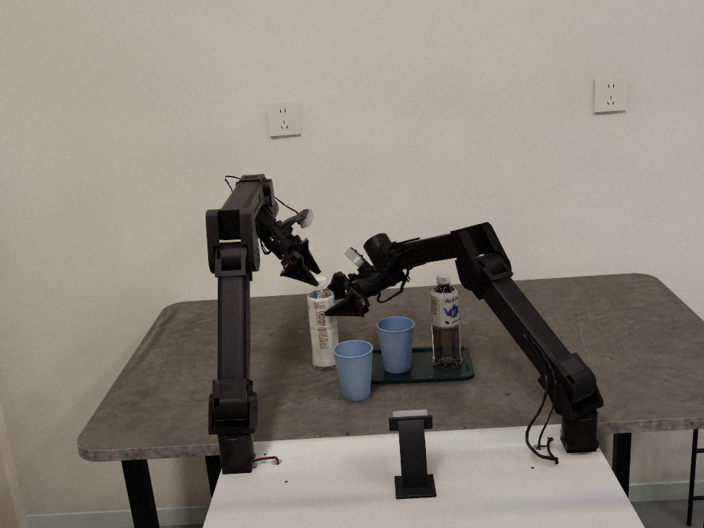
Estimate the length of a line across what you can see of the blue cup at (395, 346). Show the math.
Real size ≈ 12.7 cm
Edges: (395, 316), (395, 374)
Size in the image = 374 − 316 = 58 px
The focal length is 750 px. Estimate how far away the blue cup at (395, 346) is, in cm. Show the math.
Distance = focal length × real size ÷ size in the image = 750 × 12.7 ÷ 58 = 164.2 cm
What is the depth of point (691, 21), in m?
1.92
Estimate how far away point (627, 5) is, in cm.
190.8
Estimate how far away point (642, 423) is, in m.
1.40
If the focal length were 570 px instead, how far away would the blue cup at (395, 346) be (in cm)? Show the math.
Distance = focal length × real size ÷ size in the image = 570 × 12.7 ÷ 58 = 124.8 cm
